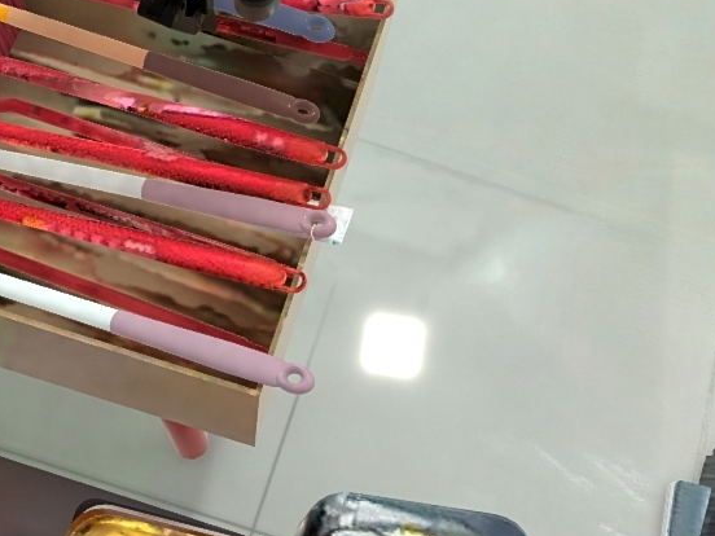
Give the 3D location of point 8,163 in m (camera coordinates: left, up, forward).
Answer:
(0.275, 0.083, 0.863)

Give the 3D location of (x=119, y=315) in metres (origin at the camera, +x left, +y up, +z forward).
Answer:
(0.170, -0.033, 0.789)

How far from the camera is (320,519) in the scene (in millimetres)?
1086

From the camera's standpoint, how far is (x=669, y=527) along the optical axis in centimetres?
146.4

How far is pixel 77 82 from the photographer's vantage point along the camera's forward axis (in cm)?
88.5

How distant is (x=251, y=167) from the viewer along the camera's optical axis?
3.579 ft

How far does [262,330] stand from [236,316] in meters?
0.028

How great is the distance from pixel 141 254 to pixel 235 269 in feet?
0.256

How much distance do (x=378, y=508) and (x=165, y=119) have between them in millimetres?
463

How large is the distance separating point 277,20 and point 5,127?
25.3 cm

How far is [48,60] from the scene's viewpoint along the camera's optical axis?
1.101m

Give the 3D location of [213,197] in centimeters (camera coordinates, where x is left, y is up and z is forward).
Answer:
(10.7, 5.3, 80.7)

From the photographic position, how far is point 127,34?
1.118 meters

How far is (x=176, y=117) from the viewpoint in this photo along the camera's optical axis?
0.845 meters

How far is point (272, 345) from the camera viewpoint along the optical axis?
2.528 ft

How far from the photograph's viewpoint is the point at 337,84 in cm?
112.6
